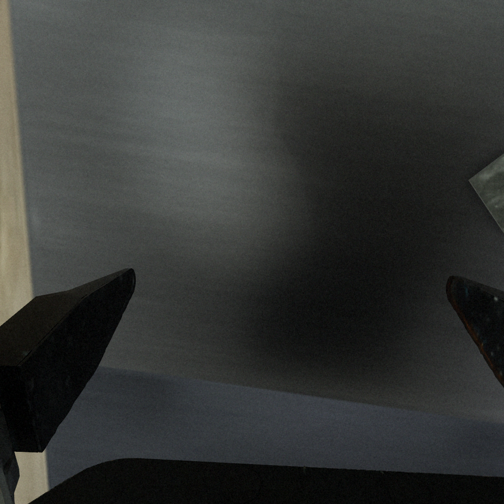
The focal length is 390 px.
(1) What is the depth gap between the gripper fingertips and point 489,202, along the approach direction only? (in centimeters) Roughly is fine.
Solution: approximately 9 centimeters
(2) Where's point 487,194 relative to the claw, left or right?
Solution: right
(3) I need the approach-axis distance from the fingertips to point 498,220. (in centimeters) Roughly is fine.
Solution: approximately 9 centimeters
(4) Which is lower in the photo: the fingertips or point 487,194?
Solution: the fingertips
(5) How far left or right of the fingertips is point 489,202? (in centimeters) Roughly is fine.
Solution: right: 12 centimeters
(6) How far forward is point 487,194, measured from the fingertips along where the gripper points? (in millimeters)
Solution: approximately 94 millimeters
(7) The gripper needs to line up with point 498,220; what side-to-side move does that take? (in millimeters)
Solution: right: 126 millimeters
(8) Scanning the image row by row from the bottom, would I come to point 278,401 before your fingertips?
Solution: yes
